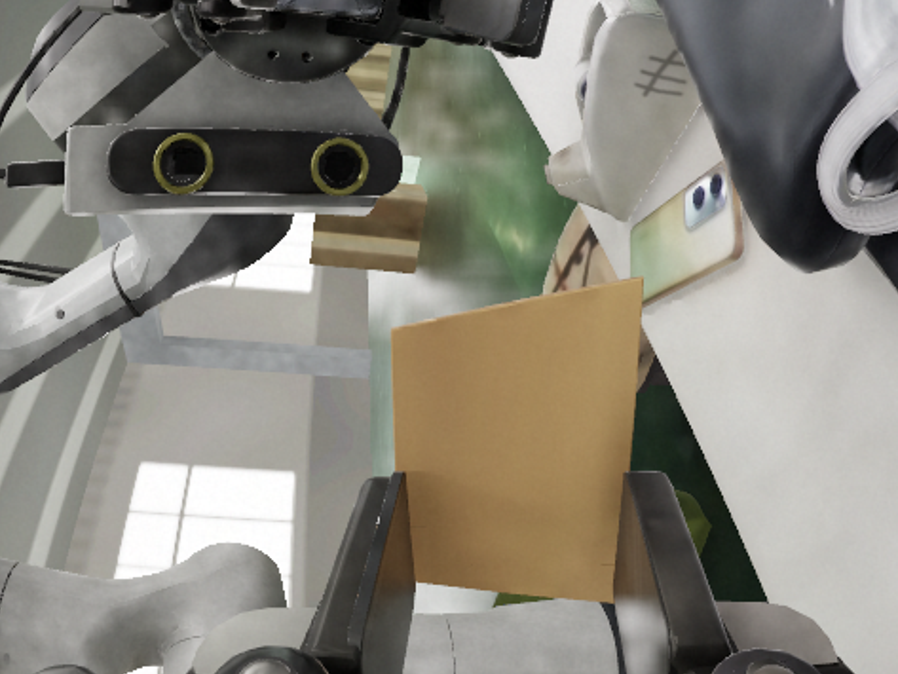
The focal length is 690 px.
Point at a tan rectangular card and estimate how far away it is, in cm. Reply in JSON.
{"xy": [517, 441], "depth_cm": 9.2}
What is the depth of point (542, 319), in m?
0.09
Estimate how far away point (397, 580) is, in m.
0.09
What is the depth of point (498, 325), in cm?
8.6
